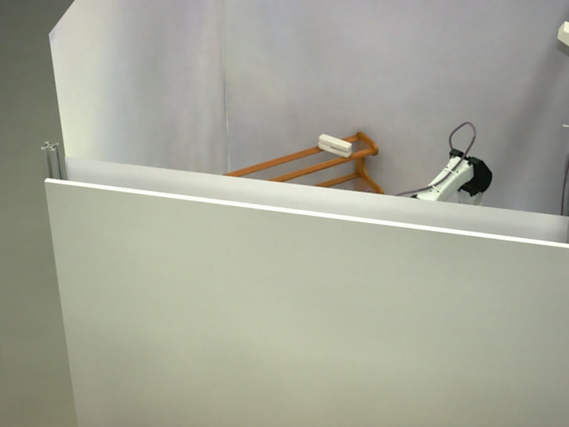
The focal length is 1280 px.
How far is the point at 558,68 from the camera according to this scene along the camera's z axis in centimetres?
357.6

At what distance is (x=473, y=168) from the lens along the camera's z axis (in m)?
3.38

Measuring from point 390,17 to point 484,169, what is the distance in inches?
20.87

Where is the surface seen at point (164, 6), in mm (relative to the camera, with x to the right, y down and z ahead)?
(-296, -508, 3152)

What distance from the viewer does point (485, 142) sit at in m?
3.77

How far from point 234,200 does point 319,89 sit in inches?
50.67

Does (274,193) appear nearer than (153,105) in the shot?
Yes

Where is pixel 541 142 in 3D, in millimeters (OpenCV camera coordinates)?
(748, -208, 3729)

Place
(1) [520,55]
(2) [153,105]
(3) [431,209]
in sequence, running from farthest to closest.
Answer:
(1) [520,55], (2) [153,105], (3) [431,209]

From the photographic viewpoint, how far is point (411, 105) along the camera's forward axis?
3751mm

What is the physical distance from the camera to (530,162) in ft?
12.39

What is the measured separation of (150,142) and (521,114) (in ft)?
3.76

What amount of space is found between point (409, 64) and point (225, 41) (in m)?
0.54

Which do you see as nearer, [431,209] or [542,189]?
[431,209]

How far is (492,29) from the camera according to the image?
3550 millimetres

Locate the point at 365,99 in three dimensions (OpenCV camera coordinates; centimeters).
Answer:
(23.8, -33.5, 377.5)

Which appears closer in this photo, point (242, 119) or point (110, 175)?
point (110, 175)

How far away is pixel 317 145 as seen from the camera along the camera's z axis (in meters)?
3.91

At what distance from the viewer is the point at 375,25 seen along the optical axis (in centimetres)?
362.3

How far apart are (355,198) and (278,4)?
130.0cm

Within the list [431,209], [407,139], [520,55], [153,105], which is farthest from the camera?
[407,139]

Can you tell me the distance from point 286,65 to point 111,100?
1024 mm

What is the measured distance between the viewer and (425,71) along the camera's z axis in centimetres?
367.5
